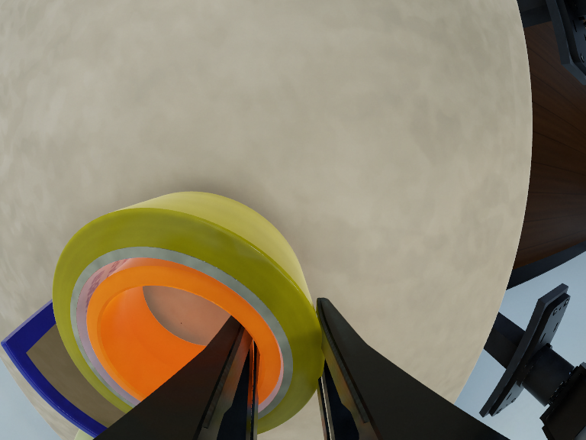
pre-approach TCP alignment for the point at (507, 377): 11.2 inches right, 8.0 inches down
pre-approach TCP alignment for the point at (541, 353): 12.3 inches right, 6.1 inches down
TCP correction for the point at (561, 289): 13.4 inches right, 3.5 inches down
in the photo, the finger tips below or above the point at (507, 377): above
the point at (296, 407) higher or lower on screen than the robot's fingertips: lower
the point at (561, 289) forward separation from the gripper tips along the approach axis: 1.7 inches
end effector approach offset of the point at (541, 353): 0.2 inches
